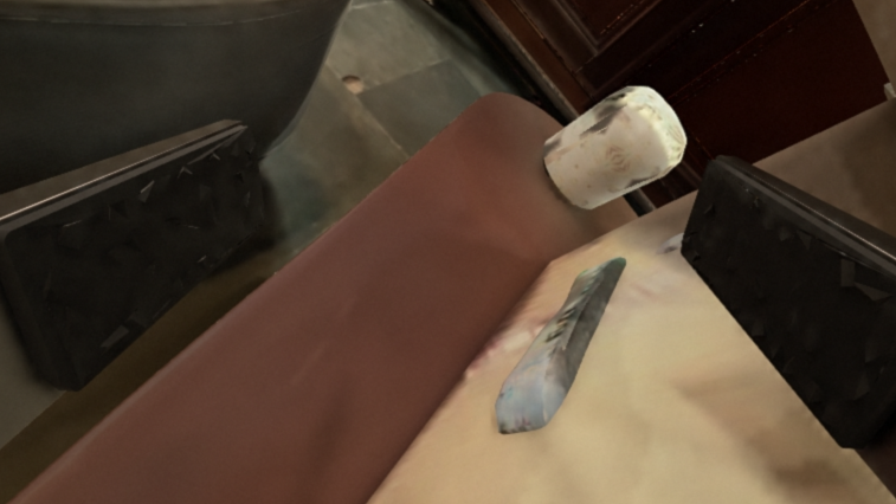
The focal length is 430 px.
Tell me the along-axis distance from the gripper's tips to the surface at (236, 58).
around 13.5 inches
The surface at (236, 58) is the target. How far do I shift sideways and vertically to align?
9.3 inches left, 0.1 inches up
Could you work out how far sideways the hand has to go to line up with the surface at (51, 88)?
12.2 inches left
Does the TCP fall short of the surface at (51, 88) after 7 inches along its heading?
yes
